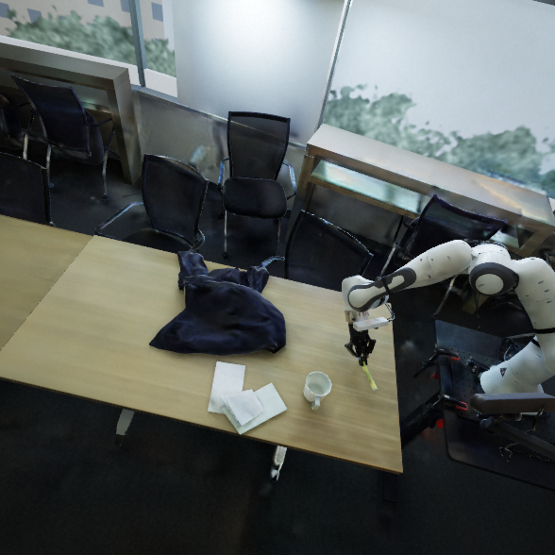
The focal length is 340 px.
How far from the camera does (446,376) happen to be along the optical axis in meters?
1.357

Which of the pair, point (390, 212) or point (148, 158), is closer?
point (148, 158)

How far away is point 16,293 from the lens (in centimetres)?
139.9

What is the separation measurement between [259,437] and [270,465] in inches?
29.68

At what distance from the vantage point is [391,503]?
5.736 ft

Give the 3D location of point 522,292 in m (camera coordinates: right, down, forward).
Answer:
(0.715, 0.043, 1.007)

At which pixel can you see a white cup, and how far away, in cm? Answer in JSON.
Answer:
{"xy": [312, 387], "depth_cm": 131.5}

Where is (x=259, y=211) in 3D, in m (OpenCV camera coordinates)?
(-0.131, -0.466, 2.438)

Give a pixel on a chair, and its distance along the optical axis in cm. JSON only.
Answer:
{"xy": [258, 199], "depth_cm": 251.8}

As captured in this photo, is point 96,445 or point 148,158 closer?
point 96,445

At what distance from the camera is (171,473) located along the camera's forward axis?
1.685 metres

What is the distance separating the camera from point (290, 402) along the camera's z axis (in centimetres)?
126.6

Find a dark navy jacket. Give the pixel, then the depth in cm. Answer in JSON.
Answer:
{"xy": [212, 301], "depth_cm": 145.9}

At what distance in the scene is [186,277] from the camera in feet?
5.096

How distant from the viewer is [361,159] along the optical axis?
2.299 meters

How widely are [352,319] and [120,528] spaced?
139.9 centimetres

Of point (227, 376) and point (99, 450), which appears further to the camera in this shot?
point (99, 450)

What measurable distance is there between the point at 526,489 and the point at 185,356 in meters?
2.030

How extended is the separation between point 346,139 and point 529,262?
70.28 inches

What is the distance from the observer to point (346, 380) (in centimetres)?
136.3
